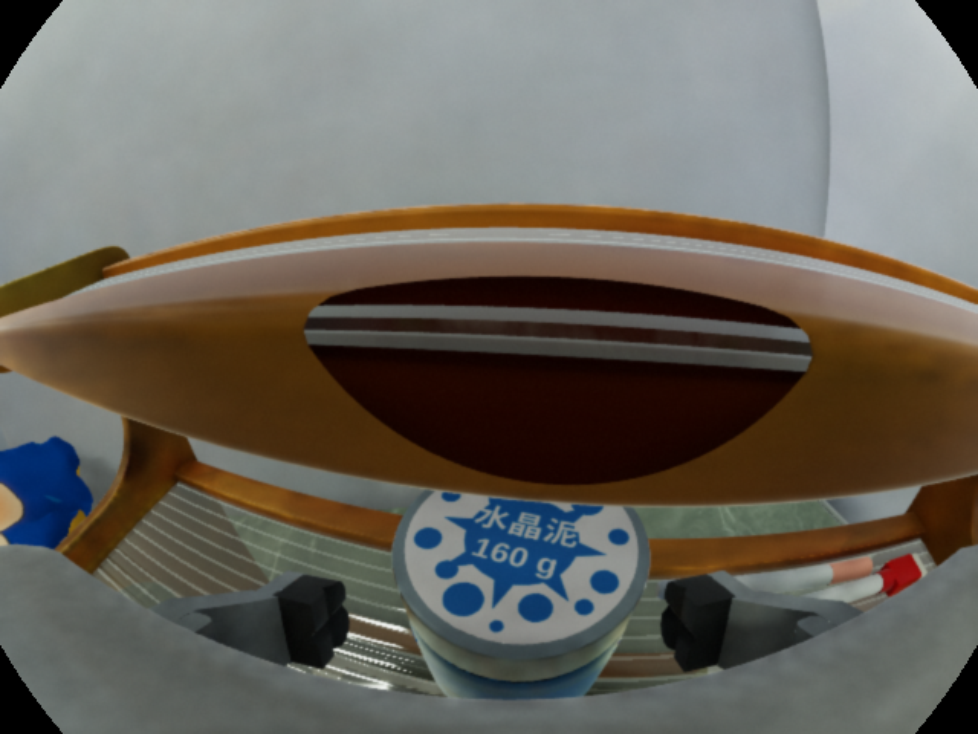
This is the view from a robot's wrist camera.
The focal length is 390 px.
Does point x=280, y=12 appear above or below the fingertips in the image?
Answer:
above
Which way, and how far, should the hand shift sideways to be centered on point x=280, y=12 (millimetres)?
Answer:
left 164
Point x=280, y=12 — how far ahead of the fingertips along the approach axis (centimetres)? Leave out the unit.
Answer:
4.7
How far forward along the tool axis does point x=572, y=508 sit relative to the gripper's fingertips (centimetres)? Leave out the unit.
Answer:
1.6
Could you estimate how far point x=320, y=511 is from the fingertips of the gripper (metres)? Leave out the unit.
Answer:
0.130
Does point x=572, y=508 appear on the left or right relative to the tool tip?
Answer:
right
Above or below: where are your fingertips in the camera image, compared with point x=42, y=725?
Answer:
above
